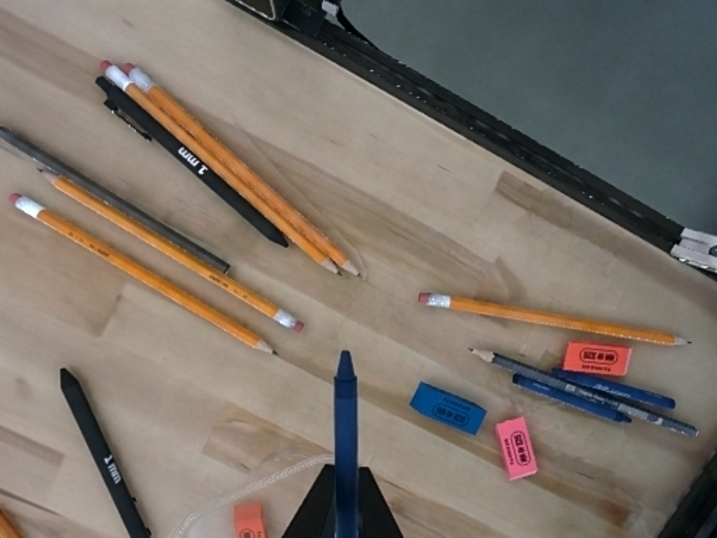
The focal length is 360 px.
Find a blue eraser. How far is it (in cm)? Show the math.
Pixel: (448, 404)
Endpoints: (414, 395), (481, 421)
Size in the image = sqrt((481 - 414)^2 + (421 - 395)^2) = 72 px
Real size ≈ 4.9 cm
Depth = focal length * real size / size in the image = 360 * 4.9 / 72 = 24.5 cm
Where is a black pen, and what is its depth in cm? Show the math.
Pixel: (115, 95)
Endpoints: (95, 82), (288, 243)
Size in the image = sqrt((288 - 95)^2 + (243 - 82)^2) = 251 px
Real size ≈ 14.5 cm
Depth = focal length * real size / size in the image = 360 * 14.5 / 251 = 20.8 cm
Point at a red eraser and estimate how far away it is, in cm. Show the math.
Pixel: (602, 363)
Endpoints: (565, 354), (628, 361)
Size in the image = sqrt((628 - 565)^2 + (361 - 354)^2) = 63 px
Real size ≈ 4.3 cm
Depth = focal length * real size / size in the image = 360 * 4.3 / 63 = 24.6 cm
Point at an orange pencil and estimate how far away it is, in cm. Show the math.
Pixel: (259, 303)
Endpoints: (36, 168), (302, 329)
Size in the image = sqrt((302 - 36)^2 + (329 - 168)^2) = 311 px
Real size ≈ 18.9 cm
Depth = focal length * real size / size in the image = 360 * 18.9 / 311 = 21.9 cm
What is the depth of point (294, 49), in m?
0.221
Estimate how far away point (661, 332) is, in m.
0.245
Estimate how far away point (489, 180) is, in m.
0.234
